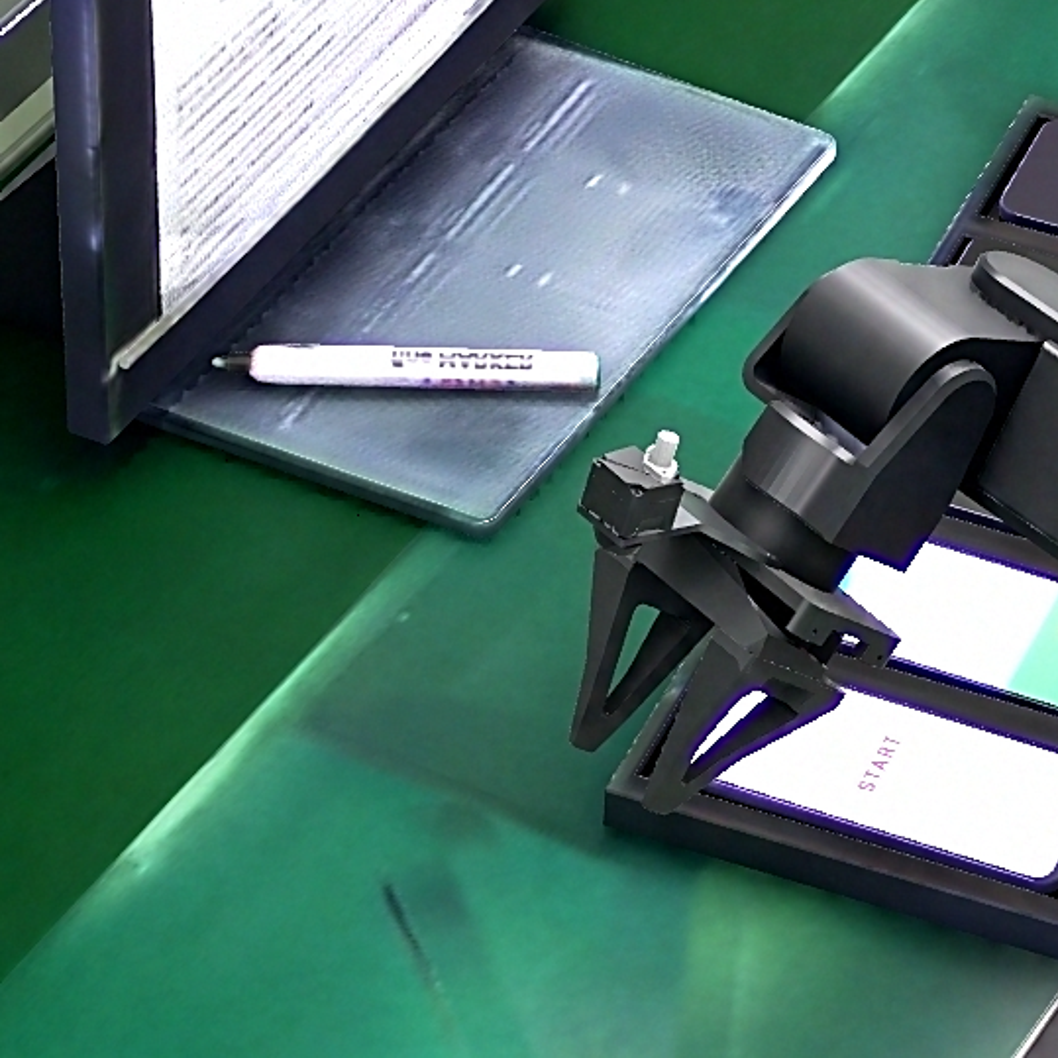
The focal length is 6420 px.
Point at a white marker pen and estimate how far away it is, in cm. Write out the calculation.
Location: (309, 360)
Edges: (212, 362), (600, 372)
Size in the image = √((600 - 212)² + (372 - 362)²) = 388 px
Real size ≈ 15.9 cm
Distance = focal length × real size / size in the image = 6420 × 15.9 / 388 = 263.1 cm
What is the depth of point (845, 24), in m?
2.893
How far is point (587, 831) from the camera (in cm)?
245.8
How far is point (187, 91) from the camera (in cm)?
254.3
